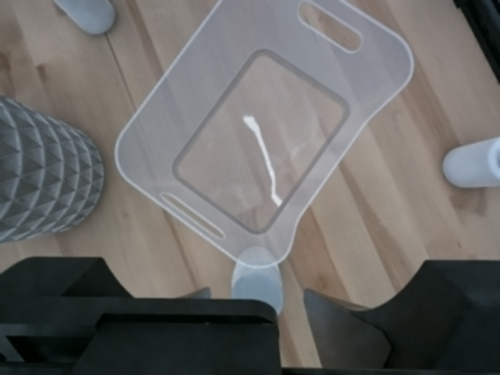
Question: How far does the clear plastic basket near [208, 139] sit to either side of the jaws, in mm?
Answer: Left 52 millimetres.

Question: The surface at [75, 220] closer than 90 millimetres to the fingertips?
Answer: No.

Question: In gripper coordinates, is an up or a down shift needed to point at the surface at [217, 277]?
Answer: Down.

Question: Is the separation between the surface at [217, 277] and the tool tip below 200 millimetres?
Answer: Yes.

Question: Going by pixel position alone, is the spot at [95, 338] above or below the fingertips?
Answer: Below.

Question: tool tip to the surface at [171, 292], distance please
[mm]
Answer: About 120 millimetres.

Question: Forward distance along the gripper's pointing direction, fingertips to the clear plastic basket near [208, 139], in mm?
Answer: About 122 millimetres.

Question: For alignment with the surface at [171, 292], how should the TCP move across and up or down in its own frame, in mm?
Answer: Left 89 millimetres, then down 63 millimetres.

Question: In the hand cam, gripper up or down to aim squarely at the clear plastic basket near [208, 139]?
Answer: Up.

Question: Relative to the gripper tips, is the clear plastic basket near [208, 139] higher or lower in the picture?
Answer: Higher.

